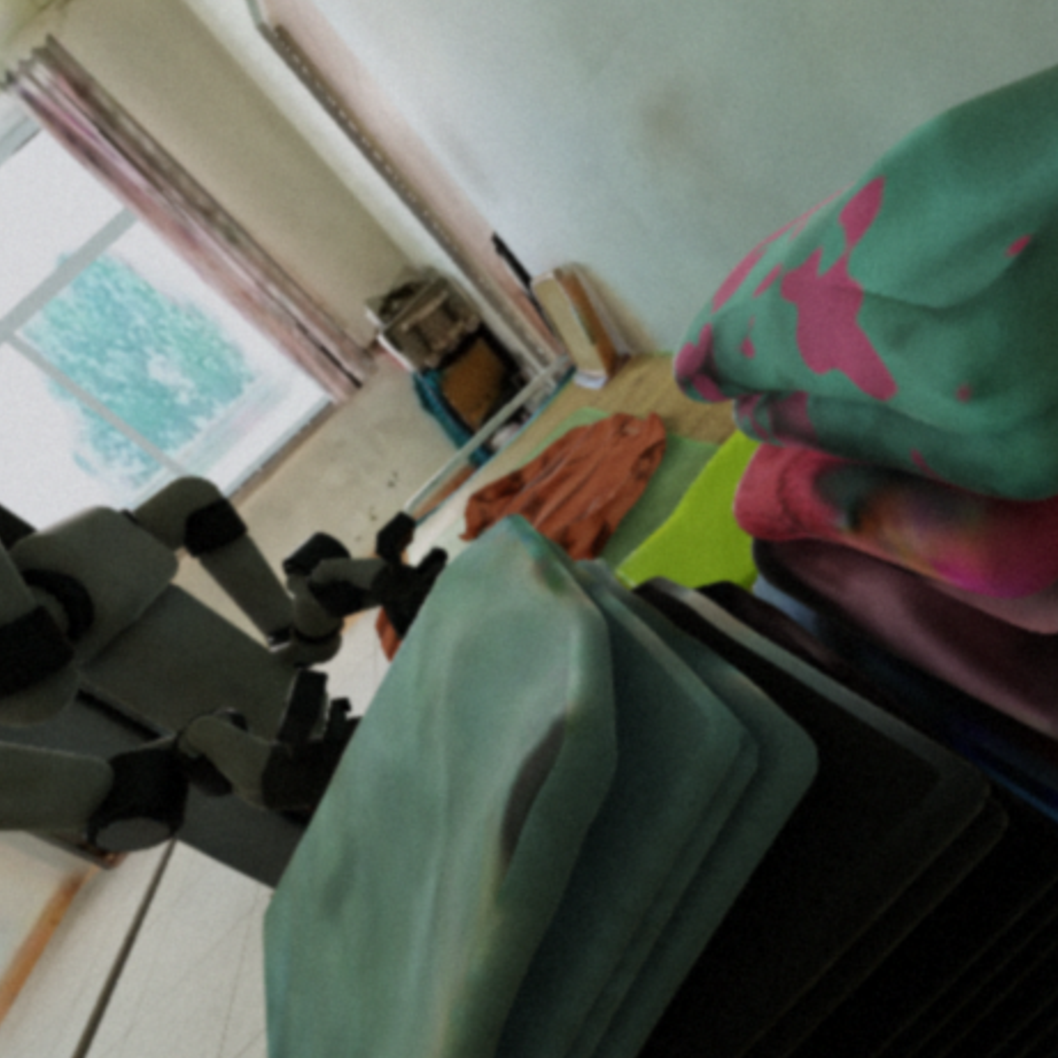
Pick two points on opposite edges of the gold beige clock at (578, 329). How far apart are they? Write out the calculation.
Real size ≈ 29.8 cm
Edges: (548, 271), (603, 376)
Size in pixels = √((603 − 548)² + (376 − 271)²) = 119 px
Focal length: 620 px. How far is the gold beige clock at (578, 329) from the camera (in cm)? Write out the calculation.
Distance from the camera = focal length × real size ÷ size in pixels = 620 × 29.8 ÷ 119 = 155.3 cm
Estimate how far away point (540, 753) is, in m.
0.181
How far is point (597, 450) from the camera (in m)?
1.327
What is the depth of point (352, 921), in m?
0.302
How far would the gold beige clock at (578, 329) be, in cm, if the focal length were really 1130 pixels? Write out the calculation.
Distance from the camera = focal length × real size ÷ size in pixels = 1130 × 29.8 ÷ 119 = 283.0 cm
